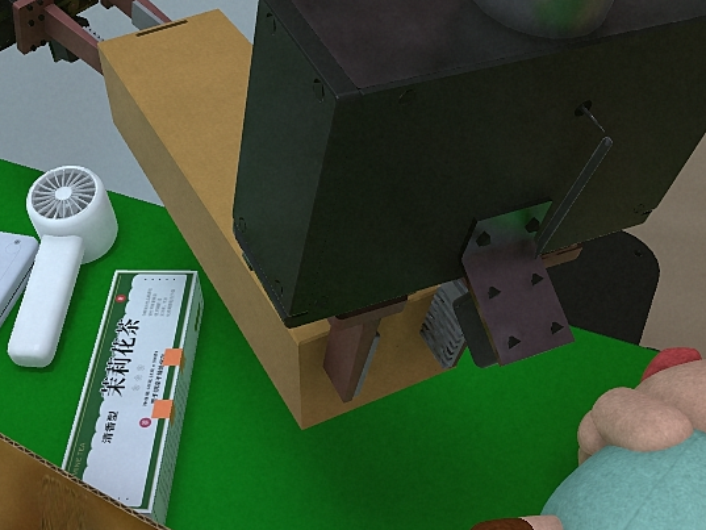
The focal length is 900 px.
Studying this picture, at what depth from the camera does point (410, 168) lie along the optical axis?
0.24 metres

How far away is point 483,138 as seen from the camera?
24.2cm

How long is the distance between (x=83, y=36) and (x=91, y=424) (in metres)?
0.24

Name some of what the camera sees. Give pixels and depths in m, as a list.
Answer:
- white handheld fan (65, 212): 0.625 m

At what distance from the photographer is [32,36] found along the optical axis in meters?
0.56

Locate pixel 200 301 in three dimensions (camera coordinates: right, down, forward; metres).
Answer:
(-0.106, 0.026, 0.618)

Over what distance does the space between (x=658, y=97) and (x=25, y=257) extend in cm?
49.7

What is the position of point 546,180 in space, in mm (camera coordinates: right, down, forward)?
(56, -24, 273)

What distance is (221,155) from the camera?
0.44 meters

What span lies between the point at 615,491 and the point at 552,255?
0.15 metres

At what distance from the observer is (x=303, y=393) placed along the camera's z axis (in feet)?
1.21

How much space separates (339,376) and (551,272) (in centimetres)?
92.7

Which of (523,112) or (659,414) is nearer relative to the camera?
(523,112)

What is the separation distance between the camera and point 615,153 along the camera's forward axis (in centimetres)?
28.0

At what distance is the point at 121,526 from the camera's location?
450mm

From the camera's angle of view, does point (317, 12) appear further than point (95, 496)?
No

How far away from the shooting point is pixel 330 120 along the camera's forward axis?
209 mm

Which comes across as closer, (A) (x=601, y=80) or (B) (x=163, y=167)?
(A) (x=601, y=80)
